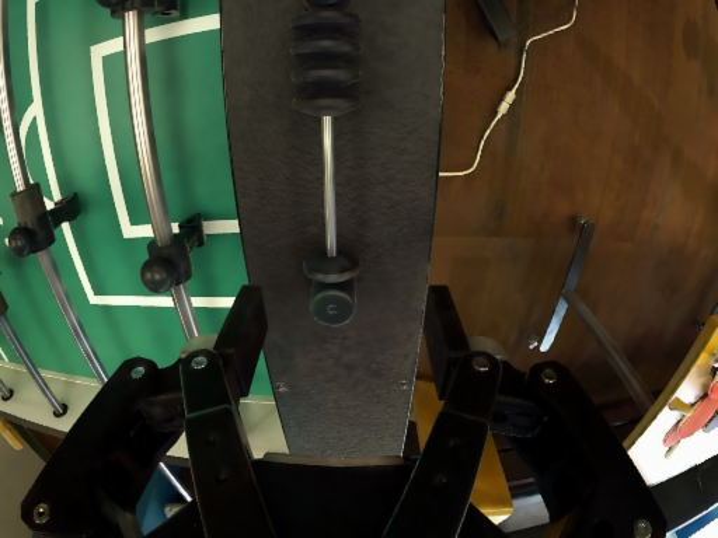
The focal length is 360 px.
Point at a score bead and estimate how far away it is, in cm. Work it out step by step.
Position in the image: (348, 269)
Opposite edges: (302, 265), (361, 265)
Apparent span = 361 - 302 = 59 px
True span ≈ 3.1 cm
Distance = focal length × true span / apparent span = 360 × 3.1 / 59 = 18.9 cm
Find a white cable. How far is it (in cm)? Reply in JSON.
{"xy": [511, 98], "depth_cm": 91.0}
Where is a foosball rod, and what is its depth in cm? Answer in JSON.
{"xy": [177, 268], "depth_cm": 25.1}
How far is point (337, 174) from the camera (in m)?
0.193
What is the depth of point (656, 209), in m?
1.107
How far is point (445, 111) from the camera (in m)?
0.953
